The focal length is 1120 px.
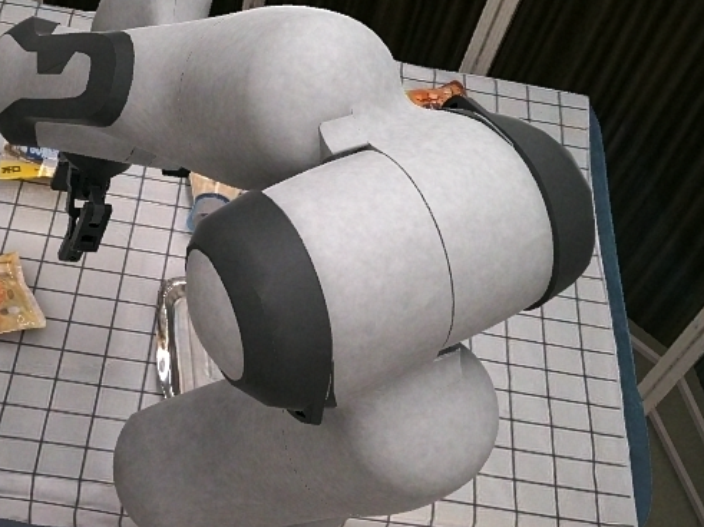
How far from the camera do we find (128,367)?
4.120 ft

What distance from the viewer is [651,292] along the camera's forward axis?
6.863ft

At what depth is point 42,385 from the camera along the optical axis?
1220 mm

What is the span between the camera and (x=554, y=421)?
1338mm

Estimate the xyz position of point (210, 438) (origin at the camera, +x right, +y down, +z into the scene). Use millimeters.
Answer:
(-97, 120, 764)

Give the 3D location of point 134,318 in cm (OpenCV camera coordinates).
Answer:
(-25.3, 6.4, 129.4)

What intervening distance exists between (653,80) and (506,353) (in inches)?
26.41

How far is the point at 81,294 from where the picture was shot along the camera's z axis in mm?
1298

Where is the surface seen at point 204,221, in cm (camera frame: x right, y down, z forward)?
(-7.1, -2.0, 53.3)

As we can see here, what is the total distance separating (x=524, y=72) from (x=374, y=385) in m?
1.504

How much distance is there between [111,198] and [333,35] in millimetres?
865

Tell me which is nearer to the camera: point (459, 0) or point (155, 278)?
point (155, 278)

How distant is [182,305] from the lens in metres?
1.313

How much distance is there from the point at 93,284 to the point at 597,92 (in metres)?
0.987

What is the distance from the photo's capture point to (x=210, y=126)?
61.4cm

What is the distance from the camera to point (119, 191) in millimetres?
1397

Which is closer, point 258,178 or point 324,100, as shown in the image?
point 324,100

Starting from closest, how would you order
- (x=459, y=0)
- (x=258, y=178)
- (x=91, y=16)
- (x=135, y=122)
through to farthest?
1. (x=258, y=178)
2. (x=135, y=122)
3. (x=91, y=16)
4. (x=459, y=0)

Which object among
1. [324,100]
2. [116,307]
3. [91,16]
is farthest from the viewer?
[91,16]

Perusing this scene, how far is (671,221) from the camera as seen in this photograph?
1965mm

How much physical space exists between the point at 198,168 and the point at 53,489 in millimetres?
615

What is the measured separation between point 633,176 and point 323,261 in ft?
5.071

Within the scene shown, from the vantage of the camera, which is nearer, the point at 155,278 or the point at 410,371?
the point at 410,371
